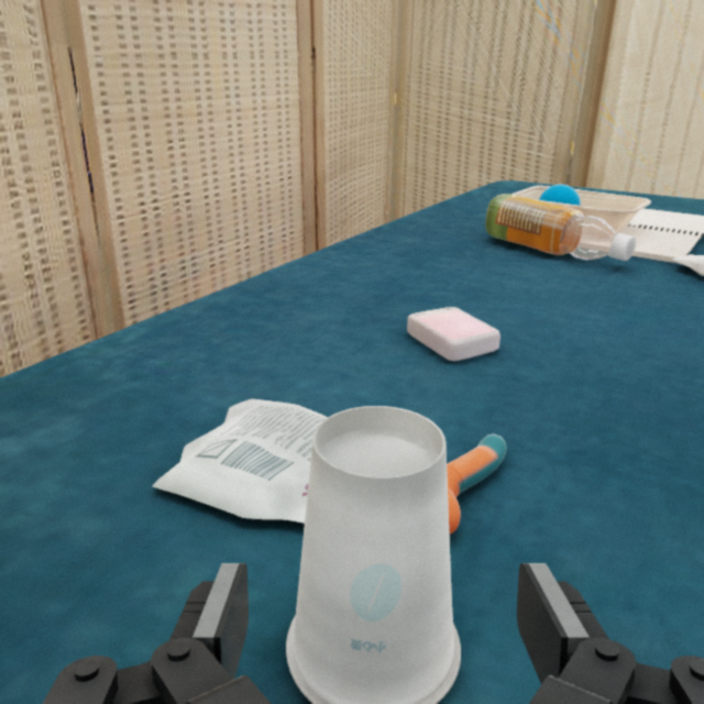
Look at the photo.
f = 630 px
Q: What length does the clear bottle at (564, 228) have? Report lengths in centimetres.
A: Around 18.0 cm.
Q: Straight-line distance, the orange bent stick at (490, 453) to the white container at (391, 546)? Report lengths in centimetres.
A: Around 18.6 cm.
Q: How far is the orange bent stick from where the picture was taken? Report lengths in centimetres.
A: Around 39.4 cm.
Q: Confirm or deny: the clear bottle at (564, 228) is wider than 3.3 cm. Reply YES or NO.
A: YES.
